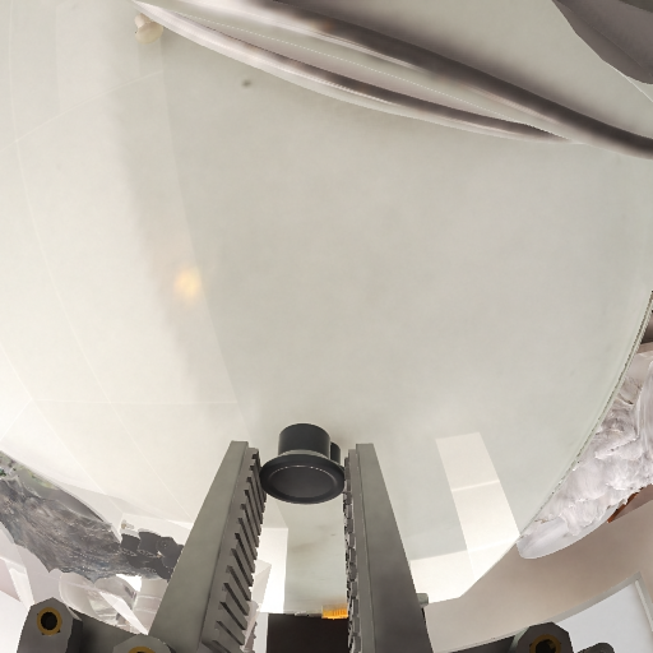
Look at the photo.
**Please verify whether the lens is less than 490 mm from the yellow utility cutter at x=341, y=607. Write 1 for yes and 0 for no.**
1

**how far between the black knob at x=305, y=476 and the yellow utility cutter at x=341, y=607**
364 mm

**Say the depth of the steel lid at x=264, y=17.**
18 mm

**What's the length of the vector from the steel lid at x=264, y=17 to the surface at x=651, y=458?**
374 mm

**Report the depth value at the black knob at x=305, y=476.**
84 mm

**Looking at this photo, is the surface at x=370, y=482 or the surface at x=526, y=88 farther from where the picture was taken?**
The surface at x=370, y=482

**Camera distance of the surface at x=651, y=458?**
183 mm

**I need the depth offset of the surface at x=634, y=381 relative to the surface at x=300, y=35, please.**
184 mm

